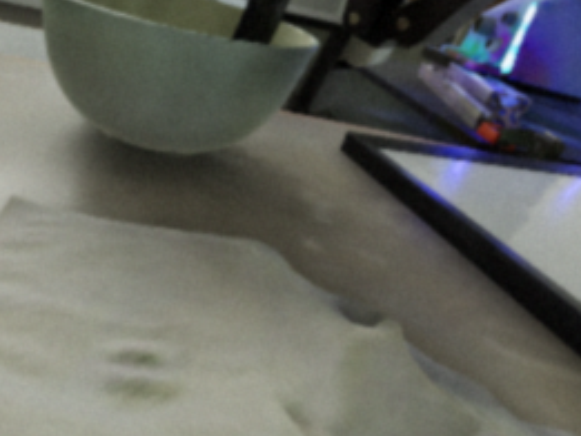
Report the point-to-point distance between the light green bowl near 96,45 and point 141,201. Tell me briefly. Approximately 7.2 centimeters.
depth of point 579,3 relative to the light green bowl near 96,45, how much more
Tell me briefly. By about 45.7 centimeters.
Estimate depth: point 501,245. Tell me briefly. Roughly 27.7 centimeters.
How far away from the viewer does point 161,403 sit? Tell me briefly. Depth: 13.0 centimeters.
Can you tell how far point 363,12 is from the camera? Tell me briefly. About 20.5 centimeters from the camera.
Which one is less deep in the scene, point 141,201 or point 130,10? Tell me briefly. point 141,201
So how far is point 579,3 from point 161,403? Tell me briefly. ~69.5 centimeters
